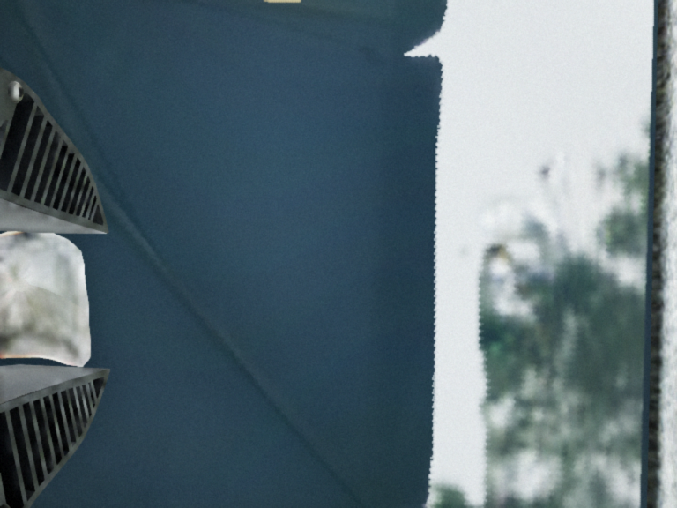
Camera distance of the point at (53, 481)? No need to be exact. That's 0.24 meters.
In this image, is the point at (394, 310) over 0.2 meters away from the camera? (Y/N) Y
What's the depth to the point at (398, 23)? No need to be exact. 0.34 meters.
I wonder if the point at (294, 33) is further away from the camera than the point at (503, 331). (Y/N) N
If I'm looking through this camera, how far away is the point at (547, 493)? No need to be exact. The point at (547, 493) sits about 0.38 meters away.
What is the depth value of the point at (400, 62)? No need to be exact. The point at (400, 62) sits about 0.33 meters away.
